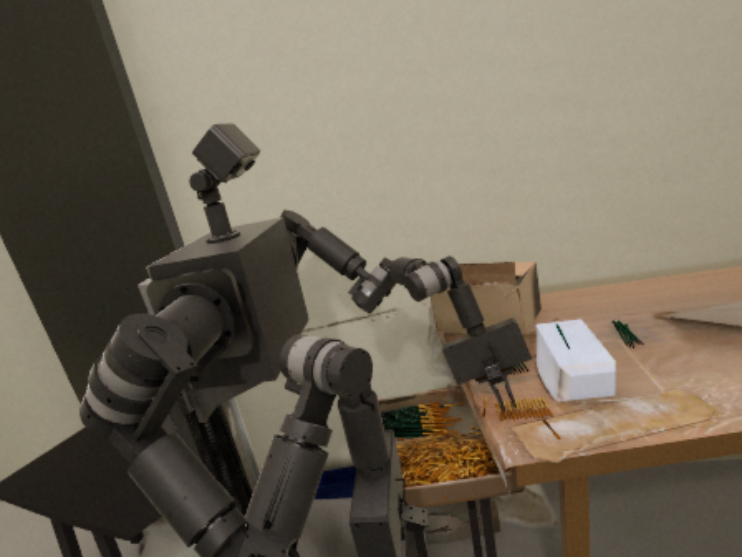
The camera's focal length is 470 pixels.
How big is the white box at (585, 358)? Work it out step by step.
Physical span ≈ 17.6 cm
Edge pixels: (536, 363), (612, 356)
Apparent span = √((612 − 536)² + (363 − 356)²) = 76 px
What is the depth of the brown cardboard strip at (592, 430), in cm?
91.2
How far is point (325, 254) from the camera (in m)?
1.21
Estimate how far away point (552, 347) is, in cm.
105.5
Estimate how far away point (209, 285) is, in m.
0.76
